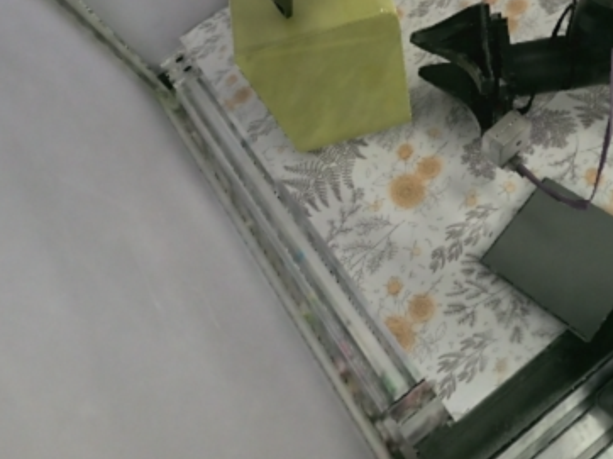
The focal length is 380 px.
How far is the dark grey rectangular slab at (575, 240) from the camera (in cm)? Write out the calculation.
Actual size ≈ 12.7 cm
Endpoints: (533, 302), (599, 207)
Apparent size = √((599 − 533)² + (302 − 207)²) = 116 px
Depth = focal length × actual size / apparent size = 380 × 12.7 / 116 = 41.6 cm
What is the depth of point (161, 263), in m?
0.294
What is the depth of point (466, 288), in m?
0.422
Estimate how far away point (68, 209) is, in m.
0.237
